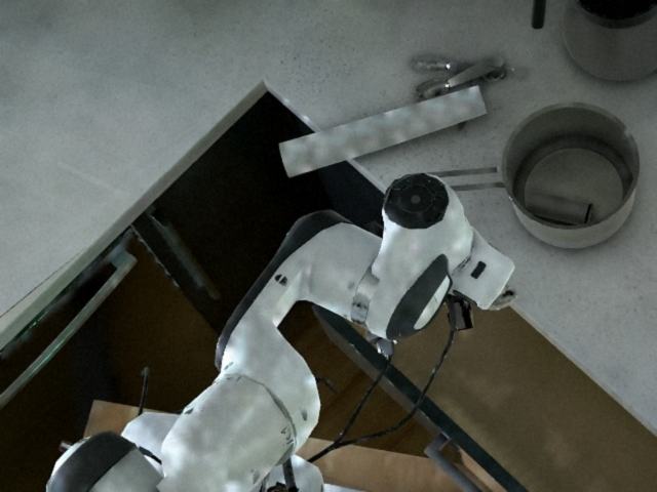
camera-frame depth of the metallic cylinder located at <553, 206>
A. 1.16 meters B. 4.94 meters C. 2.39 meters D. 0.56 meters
C
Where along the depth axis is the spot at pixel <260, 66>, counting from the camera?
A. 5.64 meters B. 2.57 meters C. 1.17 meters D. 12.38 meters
B
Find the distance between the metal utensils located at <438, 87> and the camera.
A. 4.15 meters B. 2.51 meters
B
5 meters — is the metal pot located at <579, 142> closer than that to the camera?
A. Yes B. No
A
